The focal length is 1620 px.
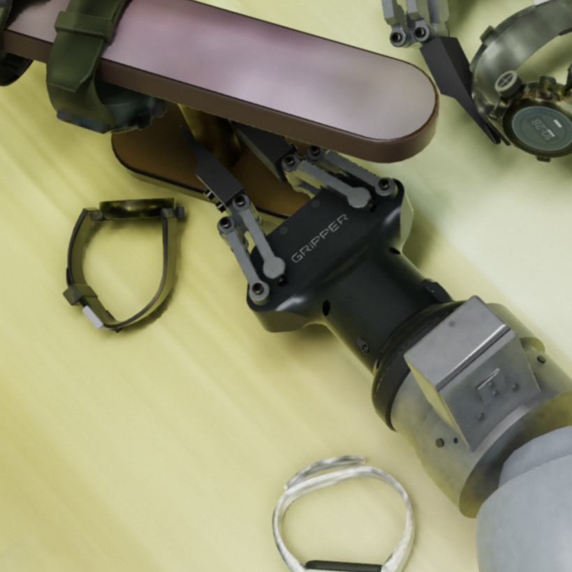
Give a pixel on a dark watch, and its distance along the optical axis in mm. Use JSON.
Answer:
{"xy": [99, 316], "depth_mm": 824}

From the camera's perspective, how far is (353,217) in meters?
0.761

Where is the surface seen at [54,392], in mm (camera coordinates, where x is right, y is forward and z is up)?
(-118, 832, -55)

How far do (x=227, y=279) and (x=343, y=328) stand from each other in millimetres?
118

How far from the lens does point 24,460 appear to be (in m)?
0.823

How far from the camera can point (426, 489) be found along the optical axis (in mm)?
789

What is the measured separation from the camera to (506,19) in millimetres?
792

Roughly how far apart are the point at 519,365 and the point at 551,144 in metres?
0.155

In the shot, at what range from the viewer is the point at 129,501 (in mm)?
809

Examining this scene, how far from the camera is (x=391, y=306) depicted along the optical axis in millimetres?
721

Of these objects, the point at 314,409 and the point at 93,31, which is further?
the point at 314,409

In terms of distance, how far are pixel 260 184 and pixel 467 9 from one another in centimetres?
15.0

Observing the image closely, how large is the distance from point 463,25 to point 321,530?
0.279 m

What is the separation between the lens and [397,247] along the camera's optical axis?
0.754 metres

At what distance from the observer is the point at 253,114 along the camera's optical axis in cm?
69.9

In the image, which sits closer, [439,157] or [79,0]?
[79,0]

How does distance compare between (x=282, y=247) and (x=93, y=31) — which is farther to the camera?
(x=282, y=247)

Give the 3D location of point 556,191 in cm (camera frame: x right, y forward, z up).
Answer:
(13.9, 82.5, 4.9)
